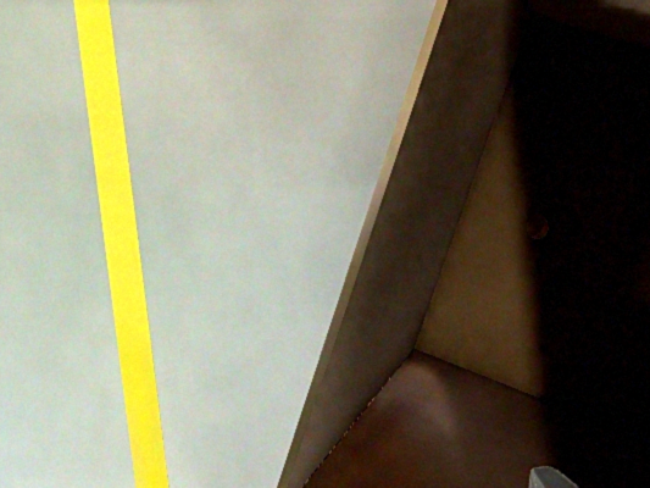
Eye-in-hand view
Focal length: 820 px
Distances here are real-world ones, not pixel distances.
A straight line from the spot at (133, 458) to the spot at (228, 327) would be 227 mm long.
The camera sees the spot at (610, 53) at a depth of 851 mm.
From where the picture was taken, the spot at (494, 321) is about 916 mm away.
The camera is separated from the spot at (378, 122) by 936 mm.
The 3D distance between the spot at (610, 53) and the spot at (494, 321) comes to 311 mm.
The spot at (133, 458) has a depth from the camera of 1077 mm.
Measured from the camera, the spot at (200, 205) is 1011 mm away.
The actual distance between the spot at (200, 205) and the spot at (372, 103) is close to 247 mm.
